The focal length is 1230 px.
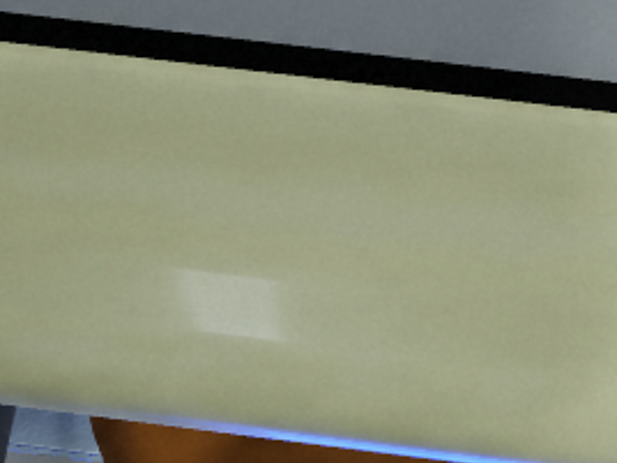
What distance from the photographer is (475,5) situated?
34mm

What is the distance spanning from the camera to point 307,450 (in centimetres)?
9.9

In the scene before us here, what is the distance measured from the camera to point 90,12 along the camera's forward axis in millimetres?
35

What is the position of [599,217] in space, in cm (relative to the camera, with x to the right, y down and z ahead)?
(0.8, 0.0, 3.3)

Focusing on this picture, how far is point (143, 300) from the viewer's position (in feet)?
0.11

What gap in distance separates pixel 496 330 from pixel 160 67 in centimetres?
1.2

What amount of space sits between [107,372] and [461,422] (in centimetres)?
1.0

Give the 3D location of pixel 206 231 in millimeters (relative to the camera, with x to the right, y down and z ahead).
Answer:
(-3, 0, 34)

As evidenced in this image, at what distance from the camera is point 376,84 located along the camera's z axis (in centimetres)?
3.5

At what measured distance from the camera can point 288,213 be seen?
0.03 metres

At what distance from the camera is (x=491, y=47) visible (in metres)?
0.03

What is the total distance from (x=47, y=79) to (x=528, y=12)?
0.01 m

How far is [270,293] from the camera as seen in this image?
0.03 m

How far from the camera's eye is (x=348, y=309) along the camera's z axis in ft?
0.11

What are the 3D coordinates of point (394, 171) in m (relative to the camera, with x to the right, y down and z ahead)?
(0.002, -0.002, 0.033)
